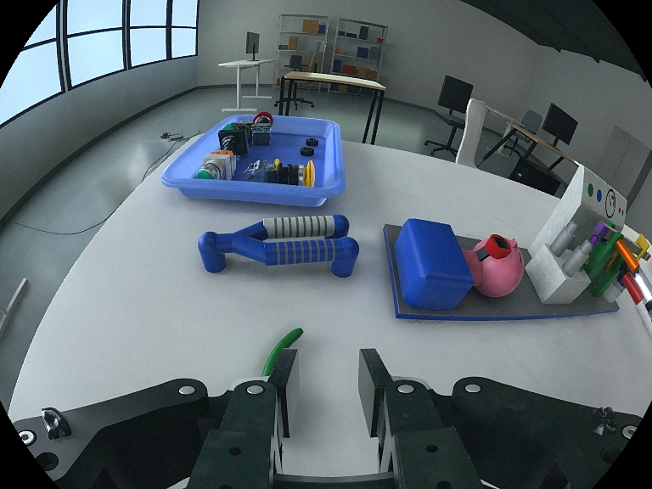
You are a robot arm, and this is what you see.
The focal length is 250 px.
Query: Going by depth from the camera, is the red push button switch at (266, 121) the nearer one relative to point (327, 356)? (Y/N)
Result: N.
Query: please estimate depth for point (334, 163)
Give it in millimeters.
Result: 300 millimeters.
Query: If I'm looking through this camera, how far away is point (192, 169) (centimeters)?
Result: 29 centimeters.
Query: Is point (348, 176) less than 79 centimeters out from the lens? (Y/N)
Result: Y.
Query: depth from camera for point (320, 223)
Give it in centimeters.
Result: 21 centimeters.
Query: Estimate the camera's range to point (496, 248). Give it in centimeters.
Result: 17 centimeters.
